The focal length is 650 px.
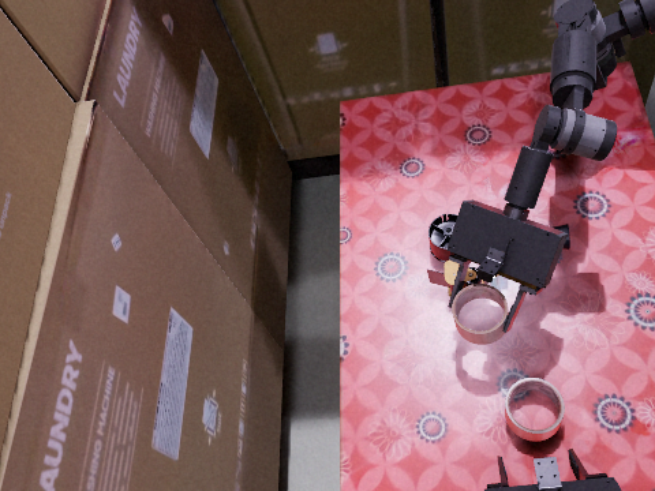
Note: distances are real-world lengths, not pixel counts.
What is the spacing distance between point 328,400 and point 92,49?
1224mm

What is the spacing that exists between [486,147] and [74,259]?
32.48 inches

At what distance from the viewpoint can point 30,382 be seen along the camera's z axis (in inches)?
29.46

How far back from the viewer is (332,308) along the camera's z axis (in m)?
2.040

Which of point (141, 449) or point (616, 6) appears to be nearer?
point (141, 449)

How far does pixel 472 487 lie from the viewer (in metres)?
1.000

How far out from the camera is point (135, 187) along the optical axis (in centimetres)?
105.4

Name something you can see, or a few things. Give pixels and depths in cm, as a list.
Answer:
- beige tape roll [489,293]: 104.3 cm
- brown carton [142,388]: 100.6 cm

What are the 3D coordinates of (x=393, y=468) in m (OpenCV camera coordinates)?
(0.106, 0.357, 1.038)

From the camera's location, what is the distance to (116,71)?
1066 millimetres

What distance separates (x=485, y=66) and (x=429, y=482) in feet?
3.892

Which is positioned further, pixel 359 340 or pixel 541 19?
pixel 541 19

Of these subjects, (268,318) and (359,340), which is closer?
(359,340)

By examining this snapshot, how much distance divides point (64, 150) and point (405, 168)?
67.5 centimetres

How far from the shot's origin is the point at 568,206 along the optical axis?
1206 millimetres

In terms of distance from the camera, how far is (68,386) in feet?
2.688

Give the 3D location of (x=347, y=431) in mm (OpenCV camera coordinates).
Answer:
(33, 311, 1083)

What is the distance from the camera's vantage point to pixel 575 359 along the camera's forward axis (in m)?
1.065
